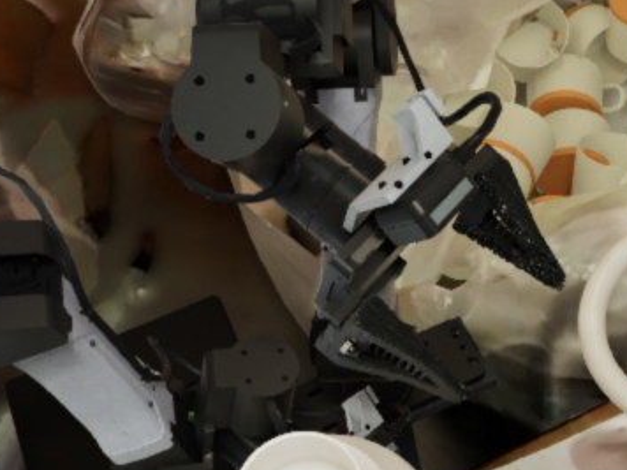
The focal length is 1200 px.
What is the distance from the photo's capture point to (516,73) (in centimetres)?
155.4

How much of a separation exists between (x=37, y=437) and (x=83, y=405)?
678mm

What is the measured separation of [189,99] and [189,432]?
42.7cm

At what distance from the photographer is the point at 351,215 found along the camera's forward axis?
0.629 m

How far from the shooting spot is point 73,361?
2.729 feet

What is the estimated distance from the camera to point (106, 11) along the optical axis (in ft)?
5.932

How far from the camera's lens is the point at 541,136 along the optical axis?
1428 millimetres

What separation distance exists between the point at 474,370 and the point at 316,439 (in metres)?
0.464

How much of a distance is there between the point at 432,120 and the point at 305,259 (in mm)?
889

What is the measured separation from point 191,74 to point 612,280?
398 millimetres

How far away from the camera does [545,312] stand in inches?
46.12

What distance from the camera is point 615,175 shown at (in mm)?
1390

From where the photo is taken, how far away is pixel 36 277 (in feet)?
2.708

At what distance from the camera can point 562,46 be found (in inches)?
61.91

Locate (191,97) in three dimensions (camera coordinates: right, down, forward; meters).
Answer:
(-0.061, -0.069, 0.606)

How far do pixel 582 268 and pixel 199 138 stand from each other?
0.647 meters

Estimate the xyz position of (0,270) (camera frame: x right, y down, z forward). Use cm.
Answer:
(-21.0, 2.4, 82.4)

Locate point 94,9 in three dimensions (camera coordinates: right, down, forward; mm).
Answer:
(-349, -360, 1937)
